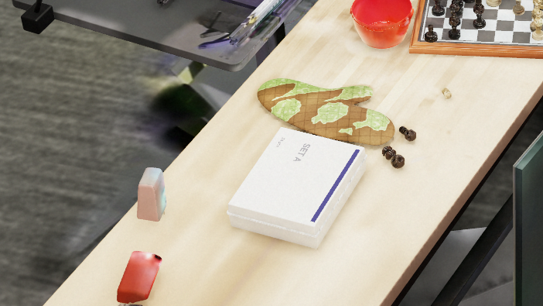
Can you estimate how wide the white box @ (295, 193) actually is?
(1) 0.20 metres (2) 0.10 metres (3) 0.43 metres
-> (1) 0.20 metres
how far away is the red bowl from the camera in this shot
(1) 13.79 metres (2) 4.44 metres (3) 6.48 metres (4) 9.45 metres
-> (2) 4.44 metres
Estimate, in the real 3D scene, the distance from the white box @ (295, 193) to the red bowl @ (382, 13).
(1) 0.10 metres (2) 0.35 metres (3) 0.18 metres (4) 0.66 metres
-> (4) 0.66 metres
